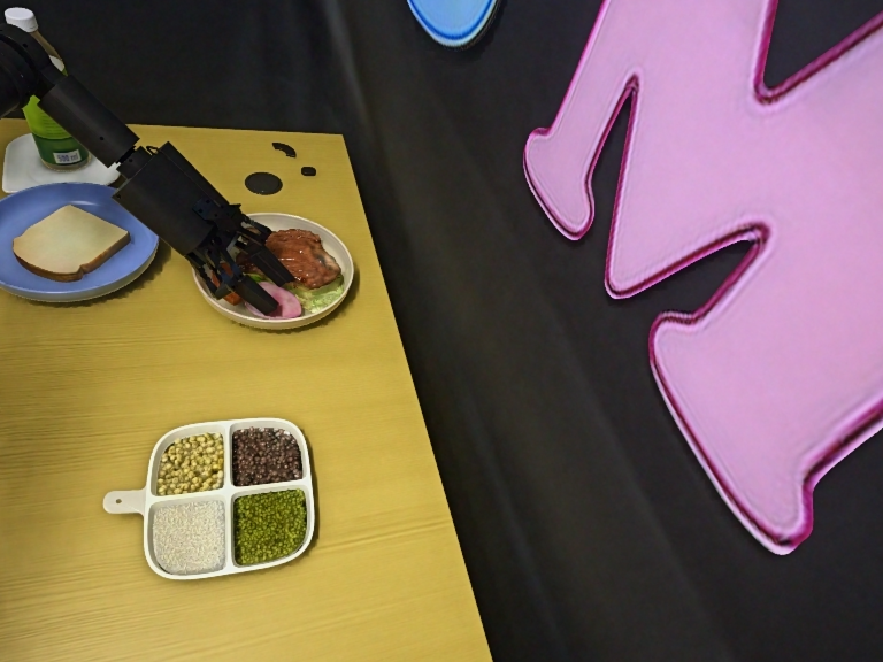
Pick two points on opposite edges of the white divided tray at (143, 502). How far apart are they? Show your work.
Actual size ≈ 16.1 cm
Edge pixels: (197, 423), (219, 575)
Size in pixels = √((219 − 197)² + (575 − 423)²) = 154 px
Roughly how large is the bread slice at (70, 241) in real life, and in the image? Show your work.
Actual size ≈ 11.2 cm
Edge pixels: (28, 270), (104, 220)
Size in pixels = √((104 − 28)² + (270 − 220)²) = 91 px
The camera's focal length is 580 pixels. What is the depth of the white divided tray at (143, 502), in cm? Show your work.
Depth = focal length × actual size ÷ size in pixels = 580 × 16.1 ÷ 154 = 60.6 cm
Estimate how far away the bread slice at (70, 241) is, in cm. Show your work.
Depth = focal length × actual size ÷ size in pixels = 580 × 11.2 ÷ 91 = 71.4 cm
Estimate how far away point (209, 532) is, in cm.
56.4
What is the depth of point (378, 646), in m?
0.543
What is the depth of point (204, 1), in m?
1.169
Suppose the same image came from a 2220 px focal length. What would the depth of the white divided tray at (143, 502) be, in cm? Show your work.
Depth = focal length × actual size ÷ size in pixels = 2220 × 16.1 ÷ 154 = 232.1 cm
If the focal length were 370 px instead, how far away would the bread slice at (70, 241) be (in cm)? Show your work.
Depth = focal length × actual size ÷ size in pixels = 370 × 11.2 ÷ 91 = 45.5 cm
